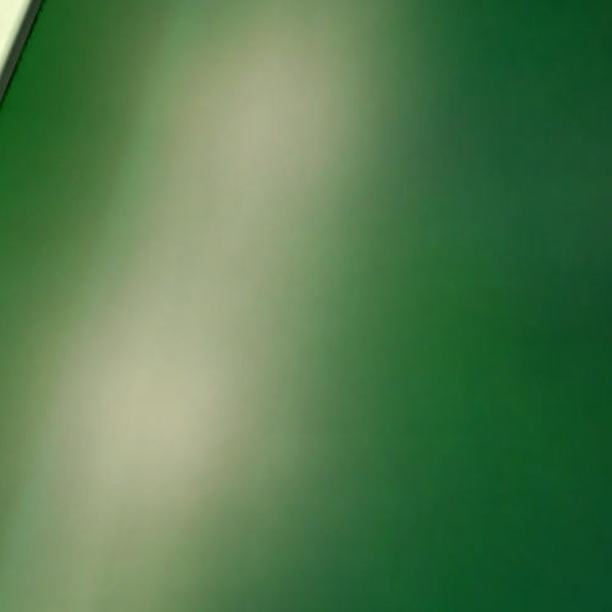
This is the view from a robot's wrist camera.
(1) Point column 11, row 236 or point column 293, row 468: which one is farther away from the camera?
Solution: Point column 11, row 236
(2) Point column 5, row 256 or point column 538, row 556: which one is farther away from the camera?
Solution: Point column 5, row 256
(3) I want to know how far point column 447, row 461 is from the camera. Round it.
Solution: About 13 centimetres
